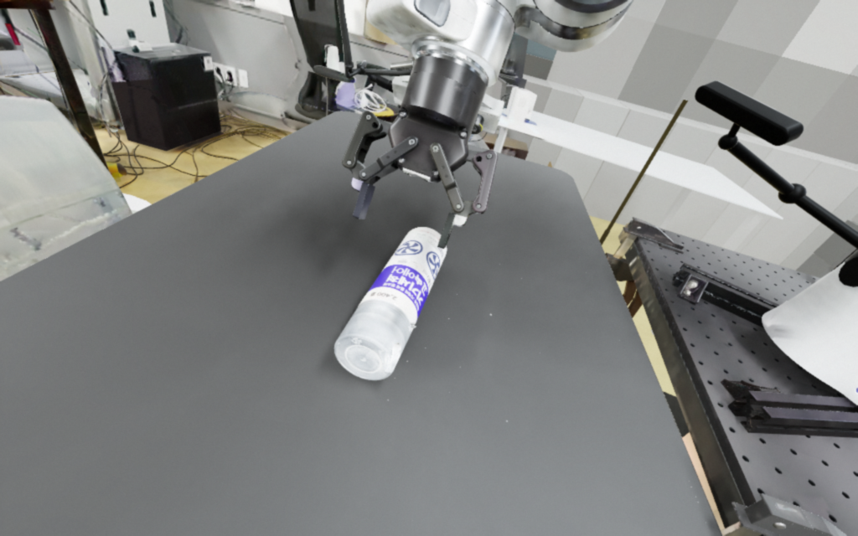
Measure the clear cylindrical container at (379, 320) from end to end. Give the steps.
Real size ≈ 7.5 cm
Edge pixels: (355, 375), (391, 303)
Size in the image = sqrt((391 - 355)^2 + (375 - 303)^2) = 80 px
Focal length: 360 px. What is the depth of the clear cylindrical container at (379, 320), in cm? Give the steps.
Distance from the camera = focal length * real size / size in the image = 360 * 7.5 / 80 = 33.8 cm
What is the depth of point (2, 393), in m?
0.264
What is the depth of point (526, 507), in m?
0.278
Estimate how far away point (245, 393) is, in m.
0.302
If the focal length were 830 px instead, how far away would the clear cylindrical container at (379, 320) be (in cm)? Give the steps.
Distance from the camera = focal length * real size / size in the image = 830 * 7.5 / 80 = 77.8 cm
